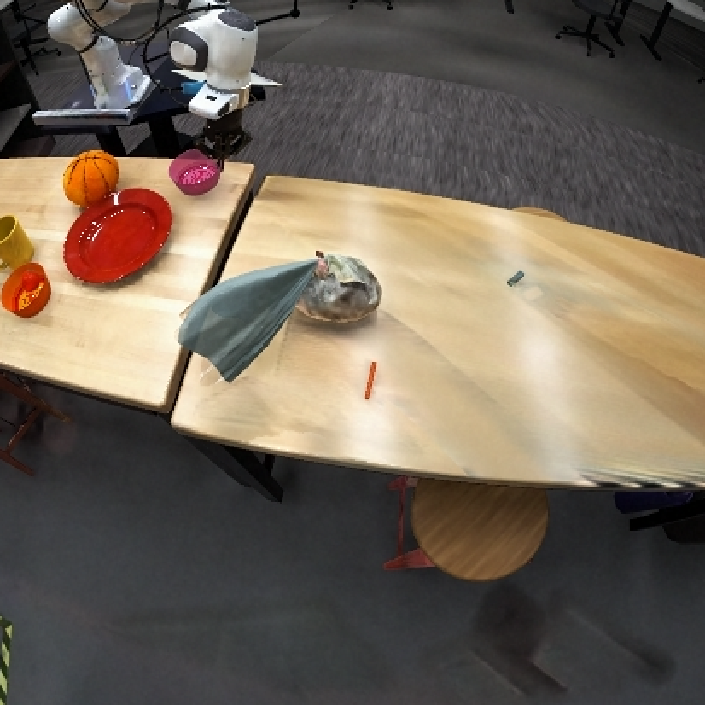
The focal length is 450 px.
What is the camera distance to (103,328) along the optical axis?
762mm

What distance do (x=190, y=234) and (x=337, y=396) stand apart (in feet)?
1.516

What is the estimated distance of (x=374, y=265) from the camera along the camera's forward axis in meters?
0.840

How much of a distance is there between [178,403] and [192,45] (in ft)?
2.037

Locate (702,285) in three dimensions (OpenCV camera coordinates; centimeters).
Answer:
(85.4, -14.9, 85.4)

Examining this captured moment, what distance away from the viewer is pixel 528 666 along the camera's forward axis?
4.185ft

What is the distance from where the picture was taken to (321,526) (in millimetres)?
1518

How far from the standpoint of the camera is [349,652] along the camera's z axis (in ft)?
4.333

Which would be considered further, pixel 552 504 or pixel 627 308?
pixel 552 504

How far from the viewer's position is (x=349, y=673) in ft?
4.222

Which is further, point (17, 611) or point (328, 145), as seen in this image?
point (328, 145)

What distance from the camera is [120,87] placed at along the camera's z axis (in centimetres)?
107.8

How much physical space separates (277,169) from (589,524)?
2.272 meters

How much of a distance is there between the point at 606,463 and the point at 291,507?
1151 millimetres

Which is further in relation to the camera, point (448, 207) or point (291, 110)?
point (291, 110)

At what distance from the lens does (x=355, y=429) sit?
0.698 meters

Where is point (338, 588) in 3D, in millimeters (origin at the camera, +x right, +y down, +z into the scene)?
(-56, 823, 1424)
